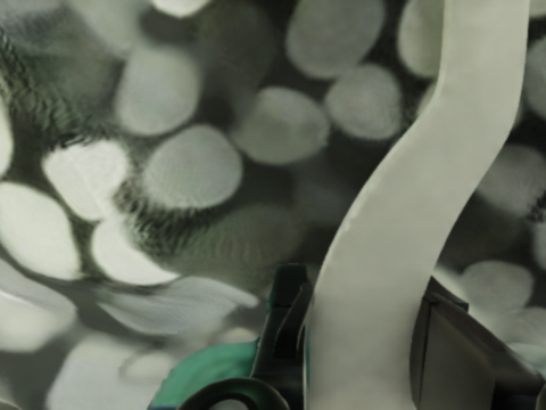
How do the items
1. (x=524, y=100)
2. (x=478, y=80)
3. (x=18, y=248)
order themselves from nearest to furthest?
1. (x=478, y=80)
2. (x=524, y=100)
3. (x=18, y=248)

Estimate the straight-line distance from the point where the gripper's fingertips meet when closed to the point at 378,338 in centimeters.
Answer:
1.9

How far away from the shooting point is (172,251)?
10.0 cm

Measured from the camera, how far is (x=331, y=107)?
0.10 metres

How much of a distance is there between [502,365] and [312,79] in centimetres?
9.2

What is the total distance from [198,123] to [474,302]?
127 millimetres

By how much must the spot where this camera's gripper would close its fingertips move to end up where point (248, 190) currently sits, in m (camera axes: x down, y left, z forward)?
(-0.029, 0.027, 0.038)

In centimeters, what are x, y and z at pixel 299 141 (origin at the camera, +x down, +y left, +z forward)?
(-2.2, -1.0, 10.3)

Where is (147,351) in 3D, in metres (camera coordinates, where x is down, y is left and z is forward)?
(0.060, 0.051, 0.126)

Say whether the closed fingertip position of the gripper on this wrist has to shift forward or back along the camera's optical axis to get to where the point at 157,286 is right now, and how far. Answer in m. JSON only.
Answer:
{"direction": "forward", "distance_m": 0.037}

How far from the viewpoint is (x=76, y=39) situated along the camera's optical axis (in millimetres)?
100

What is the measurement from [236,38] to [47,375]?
14.8cm

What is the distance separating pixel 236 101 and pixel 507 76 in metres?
0.08

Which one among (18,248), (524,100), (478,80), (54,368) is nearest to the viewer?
(478,80)

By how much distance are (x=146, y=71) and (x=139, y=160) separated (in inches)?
1.16

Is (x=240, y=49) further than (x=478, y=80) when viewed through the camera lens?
Yes

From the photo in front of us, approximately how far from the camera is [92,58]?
10.1 cm

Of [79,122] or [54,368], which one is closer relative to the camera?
[79,122]

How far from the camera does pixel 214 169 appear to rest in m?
0.11

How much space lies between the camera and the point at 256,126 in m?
0.10

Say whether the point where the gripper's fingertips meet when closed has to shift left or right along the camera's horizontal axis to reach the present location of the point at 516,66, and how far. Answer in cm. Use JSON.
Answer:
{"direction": "right", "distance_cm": 1.7}

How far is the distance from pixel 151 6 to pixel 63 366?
0.455 ft

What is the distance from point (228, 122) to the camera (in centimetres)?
10.4

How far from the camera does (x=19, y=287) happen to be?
11.5cm

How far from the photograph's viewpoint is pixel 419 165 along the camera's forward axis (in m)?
0.04

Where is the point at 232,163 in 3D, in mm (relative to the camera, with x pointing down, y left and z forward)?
(-15, 14, 108)

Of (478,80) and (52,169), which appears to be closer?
(478,80)
